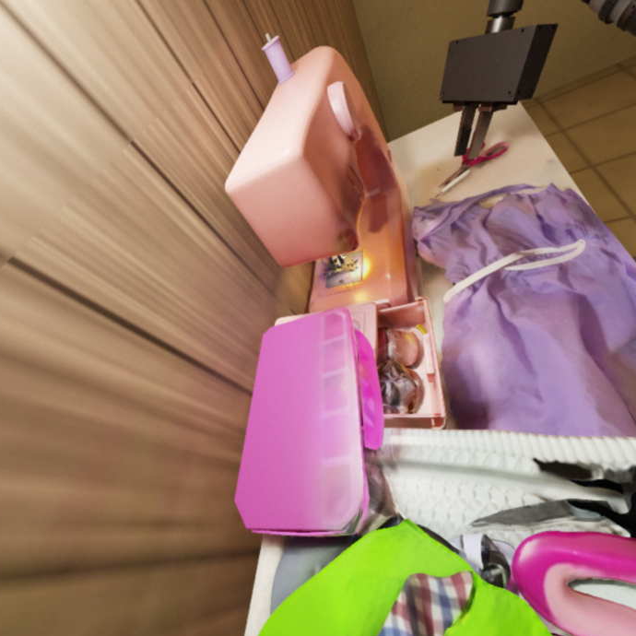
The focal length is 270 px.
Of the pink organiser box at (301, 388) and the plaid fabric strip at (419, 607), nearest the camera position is the plaid fabric strip.
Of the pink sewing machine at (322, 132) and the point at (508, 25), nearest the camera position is the pink sewing machine at (322, 132).
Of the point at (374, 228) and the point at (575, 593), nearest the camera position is the point at (575, 593).
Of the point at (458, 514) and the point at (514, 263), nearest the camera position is the point at (458, 514).
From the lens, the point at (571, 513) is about 17 centimetres away.
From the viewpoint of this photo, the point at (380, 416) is 22 centimetres away.
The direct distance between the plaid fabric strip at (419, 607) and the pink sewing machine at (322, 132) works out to 41 centimetres.
